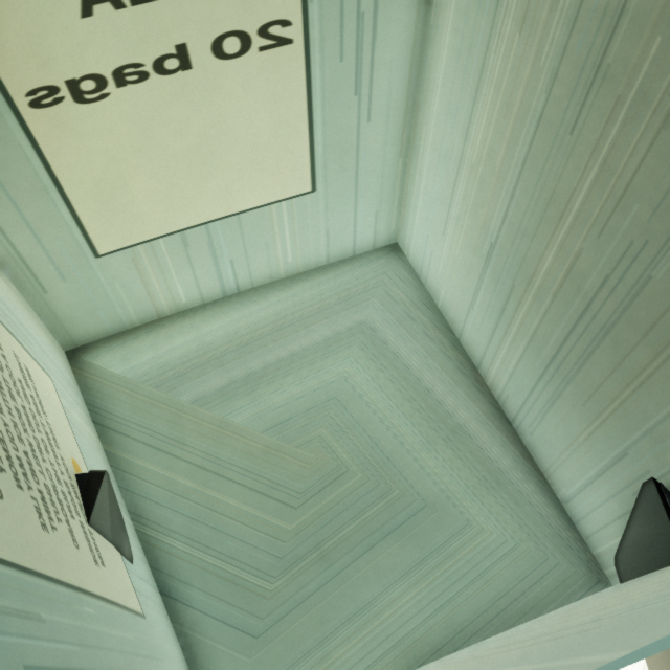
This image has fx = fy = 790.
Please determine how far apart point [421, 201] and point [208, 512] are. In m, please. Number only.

0.065

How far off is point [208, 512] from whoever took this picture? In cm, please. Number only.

13.7

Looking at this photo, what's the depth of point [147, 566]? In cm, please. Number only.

13.0

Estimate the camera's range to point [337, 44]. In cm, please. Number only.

10.5

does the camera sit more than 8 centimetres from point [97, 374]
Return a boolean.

true

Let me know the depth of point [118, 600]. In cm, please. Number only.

9.4

